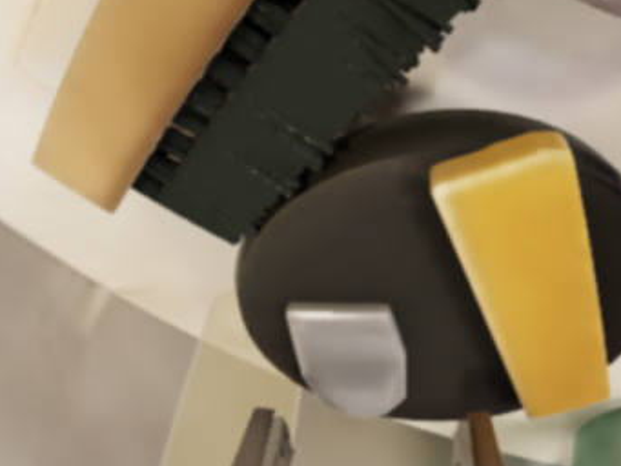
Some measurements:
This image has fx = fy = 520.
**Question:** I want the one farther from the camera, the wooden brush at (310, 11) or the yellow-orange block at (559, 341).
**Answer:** the yellow-orange block

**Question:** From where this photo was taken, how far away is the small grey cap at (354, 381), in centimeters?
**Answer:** 12.6 centimeters

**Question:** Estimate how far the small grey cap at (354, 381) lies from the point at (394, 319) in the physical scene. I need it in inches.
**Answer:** 1.0 inches

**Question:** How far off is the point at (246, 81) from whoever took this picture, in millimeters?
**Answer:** 75 millimeters

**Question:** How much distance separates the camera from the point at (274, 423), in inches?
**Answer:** 4.1 inches

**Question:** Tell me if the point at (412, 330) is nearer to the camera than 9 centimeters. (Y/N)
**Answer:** N

